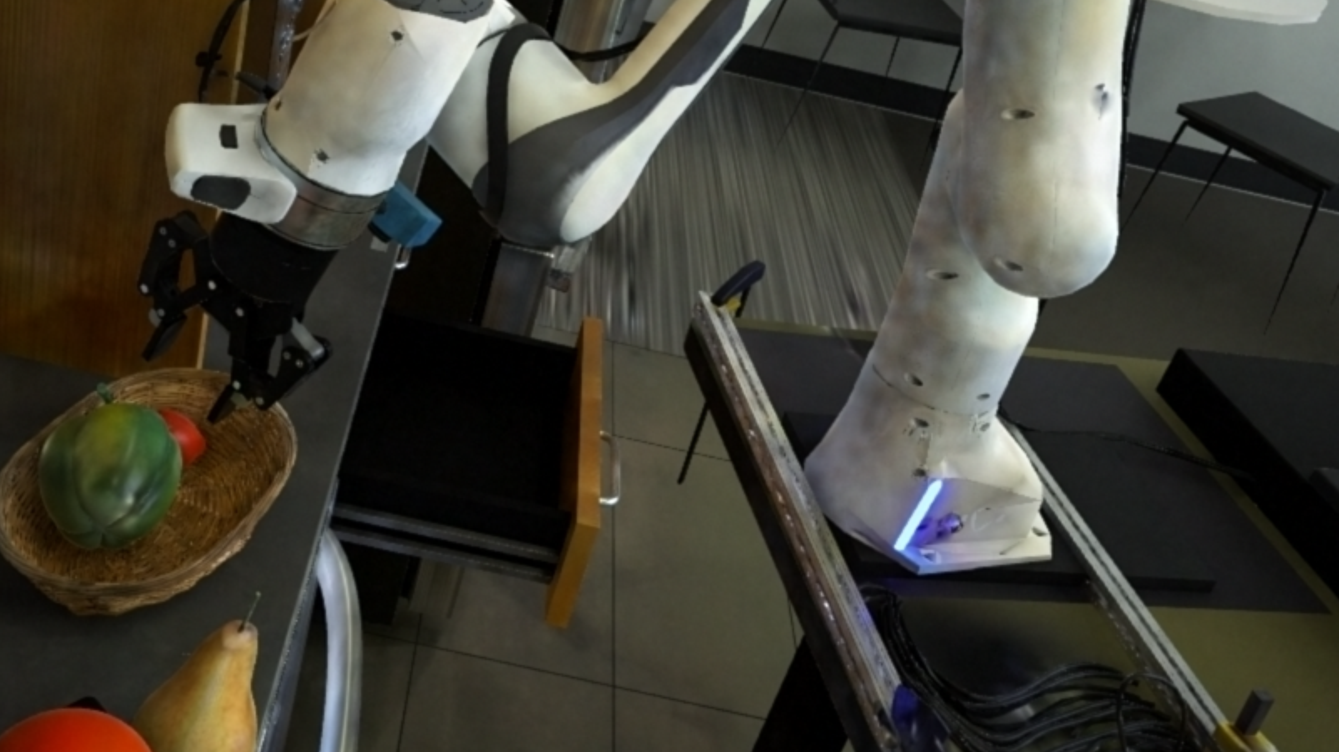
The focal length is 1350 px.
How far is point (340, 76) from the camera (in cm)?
72.7
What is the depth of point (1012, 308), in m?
1.07
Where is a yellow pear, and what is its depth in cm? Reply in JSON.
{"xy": [216, 742], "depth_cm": 69.7}
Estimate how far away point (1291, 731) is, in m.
1.07
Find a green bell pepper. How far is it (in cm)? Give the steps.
Location: (104, 482)
Edge pixels: (57, 527), (163, 417)
Size in pixels = sqrt((163 - 57)**2 + (527 - 417)**2) = 153 px
Real size ~ 9.1 cm
Distance from the camera = focal length * real size / size in pixels = 1350 * 9.1 / 153 = 80.3 cm
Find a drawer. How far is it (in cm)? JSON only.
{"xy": [462, 403], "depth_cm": 128.6}
